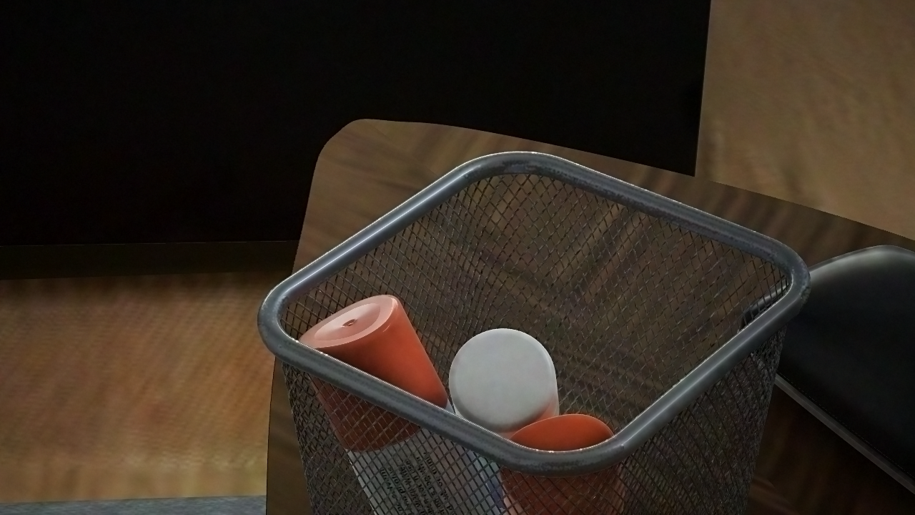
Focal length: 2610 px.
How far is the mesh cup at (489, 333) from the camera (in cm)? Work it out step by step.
True size ≈ 11.5 cm
Endpoints: (258, 333), (784, 333)
Size in pixels = 784 - 258 = 526 px
Depth = focal length · true size / size in pixels = 2610 · 11.5 / 526 = 57.1 cm
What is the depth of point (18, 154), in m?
2.294
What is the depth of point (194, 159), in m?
2.314
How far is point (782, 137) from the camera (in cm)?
262.1
